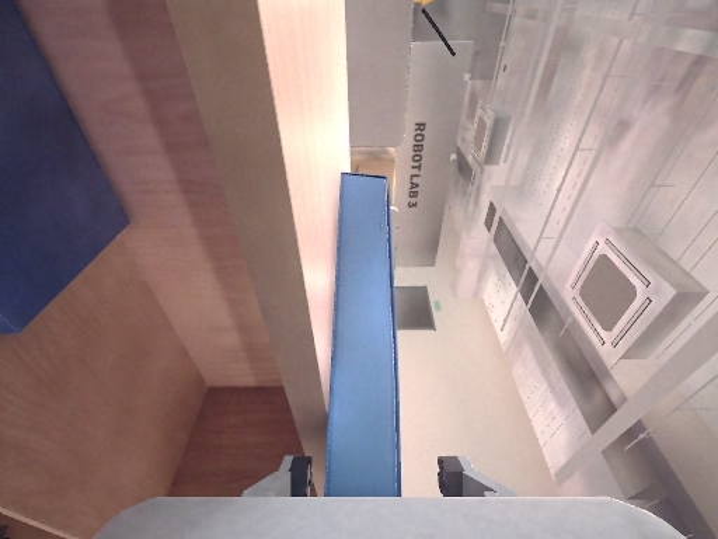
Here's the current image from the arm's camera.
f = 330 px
<question>Need depth of the blue folder at pixel [363, 256] from the camera. I need it in centimeters. Format: JSON</question>
<answer>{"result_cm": 23}</answer>
<question>Of pixel [111, 164] and pixel [286, 414], is the latter farther from the camera? Format: JSON</question>
<answer>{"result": true}</answer>
<question>How far is pixel [111, 164] from the blue folder at pixel [363, 256] in centimeters? Format: JSON</question>
<answer>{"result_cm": 48}</answer>
<question>What's the camera's distance to pixel [31, 89] in centimeters? Format: JSON</question>
<answer>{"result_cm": 39}</answer>
<question>Which of these two is further from the camera: pixel [338, 378], pixel [218, 324]? Format: JSON</question>
<answer>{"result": "pixel [218, 324]"}</answer>
